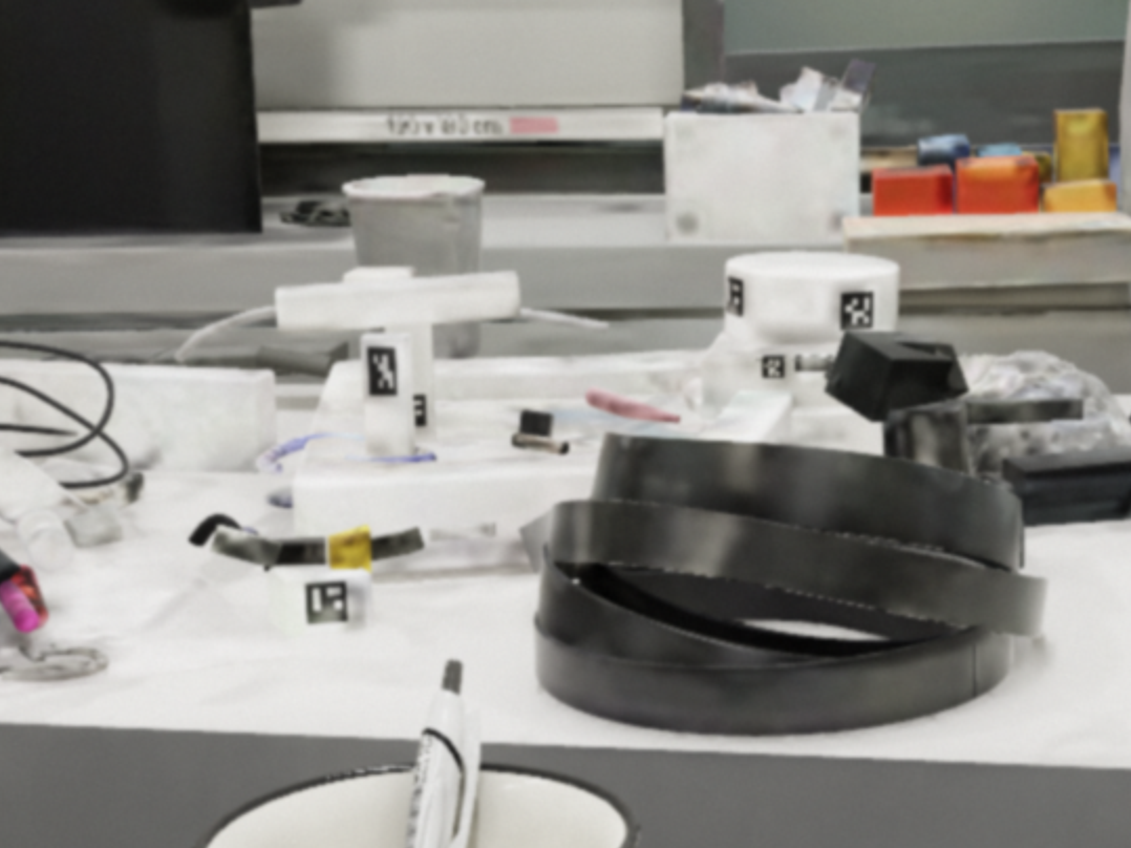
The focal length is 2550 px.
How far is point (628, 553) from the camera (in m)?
1.006
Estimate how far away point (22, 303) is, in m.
1.970
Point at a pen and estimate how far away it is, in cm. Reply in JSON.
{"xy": [431, 807], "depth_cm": 58.3}
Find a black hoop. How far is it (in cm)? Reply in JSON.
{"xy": [588, 519], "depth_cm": 102.6}
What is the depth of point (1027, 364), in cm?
145.6
